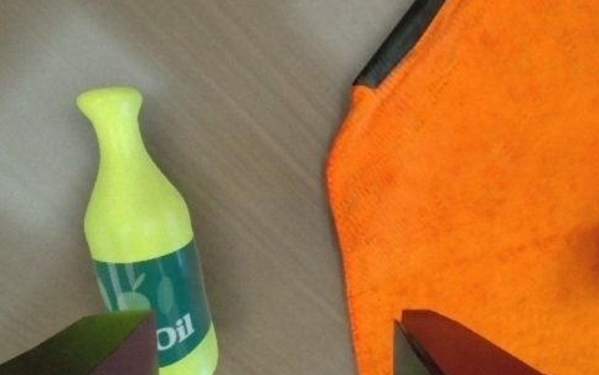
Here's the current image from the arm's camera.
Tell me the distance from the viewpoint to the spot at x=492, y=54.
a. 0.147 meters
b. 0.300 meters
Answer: a
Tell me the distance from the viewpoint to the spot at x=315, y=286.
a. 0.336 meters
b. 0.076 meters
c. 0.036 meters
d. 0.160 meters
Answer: d
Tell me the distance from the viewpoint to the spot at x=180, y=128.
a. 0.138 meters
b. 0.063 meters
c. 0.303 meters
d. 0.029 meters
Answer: a
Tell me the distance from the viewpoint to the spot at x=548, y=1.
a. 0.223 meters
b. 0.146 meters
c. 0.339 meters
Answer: b
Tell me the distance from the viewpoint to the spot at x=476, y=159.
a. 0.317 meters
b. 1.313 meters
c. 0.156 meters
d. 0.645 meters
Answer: c
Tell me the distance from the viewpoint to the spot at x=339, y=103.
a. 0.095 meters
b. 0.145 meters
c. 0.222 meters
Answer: b
